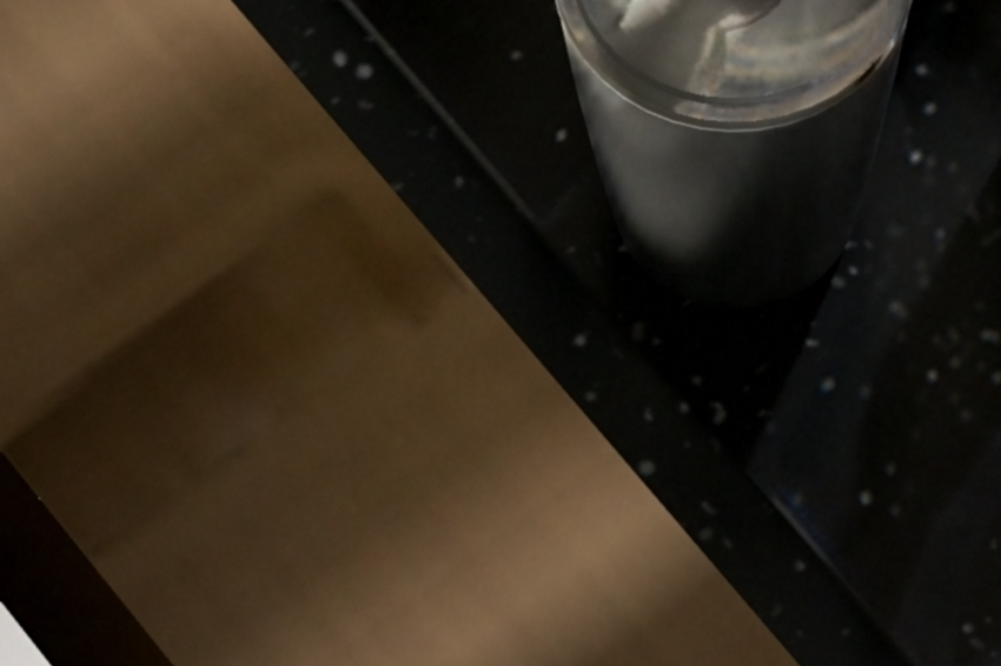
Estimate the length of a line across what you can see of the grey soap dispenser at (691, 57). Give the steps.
Actual span ~ 7.4 cm
Opposite edges: (566, 43), (893, 82)
Apparent span = sqrt((893 - 566)**2 + (82 - 43)**2) = 329 px
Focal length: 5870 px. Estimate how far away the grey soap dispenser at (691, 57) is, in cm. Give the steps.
Distance = focal length * actual span / apparent span = 5870 * 7.4 / 329 = 132.0 cm
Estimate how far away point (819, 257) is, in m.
1.371
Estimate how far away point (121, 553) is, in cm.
221.7
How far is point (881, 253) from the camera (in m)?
1.394
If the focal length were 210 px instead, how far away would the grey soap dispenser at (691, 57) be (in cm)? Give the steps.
Distance = focal length * actual span / apparent span = 210 * 7.4 / 329 = 4.7 cm
